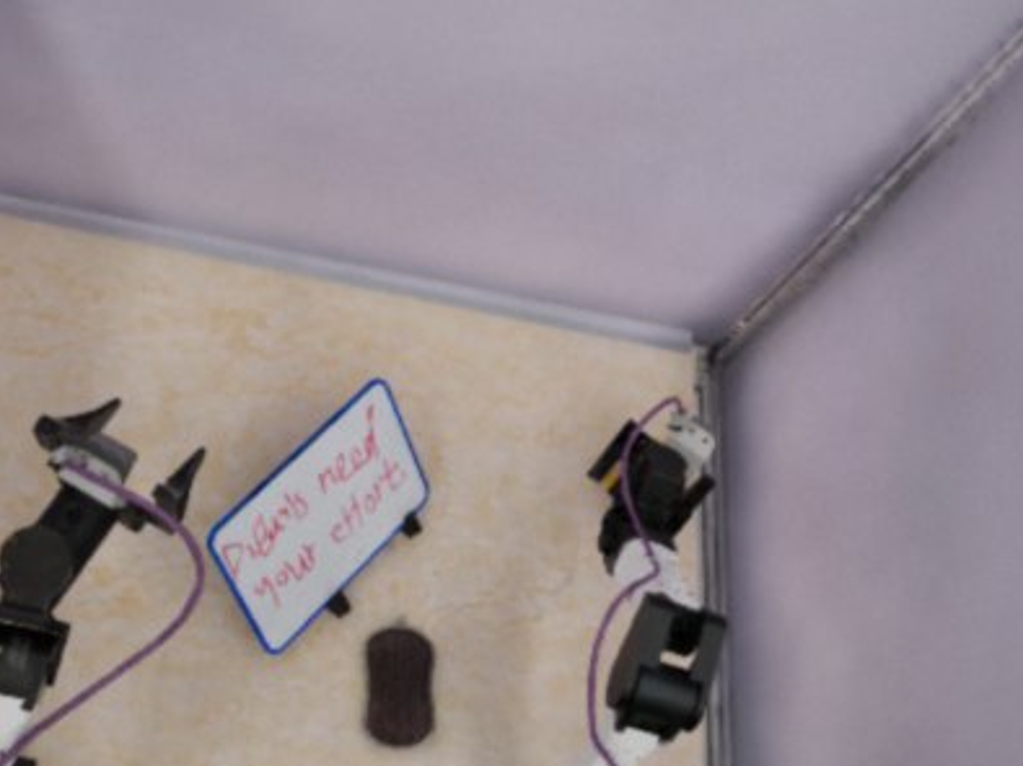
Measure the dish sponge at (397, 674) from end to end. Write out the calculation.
Physical span ≈ 16.6 cm
Endpoints: (397, 618), (397, 750)
Span in pixels = 750 - 618 = 132 px
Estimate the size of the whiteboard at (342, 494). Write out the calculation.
Physical span ≈ 29.9 cm
Endpoints: (237, 599), (406, 431)
Span in pixels = √((406 - 237)² + (599 - 431)²) = 238 px
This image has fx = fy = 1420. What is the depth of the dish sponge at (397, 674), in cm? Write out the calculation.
Depth = focal length · physical span / span in pixels = 1420 · 16.6 / 132 = 178.6 cm
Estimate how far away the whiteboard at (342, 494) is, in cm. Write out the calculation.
Depth = focal length · physical span / span in pixels = 1420 · 29.9 / 238 = 178.4 cm
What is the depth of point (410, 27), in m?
1.544
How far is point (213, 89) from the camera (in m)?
1.642
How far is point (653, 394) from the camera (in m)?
2.074
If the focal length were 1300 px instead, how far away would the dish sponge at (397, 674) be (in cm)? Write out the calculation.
Depth = focal length · physical span / span in pixels = 1300 · 16.6 / 132 = 163.5 cm
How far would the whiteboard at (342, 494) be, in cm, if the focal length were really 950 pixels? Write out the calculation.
Depth = focal length · physical span / span in pixels = 950 · 29.9 / 238 = 119.3 cm
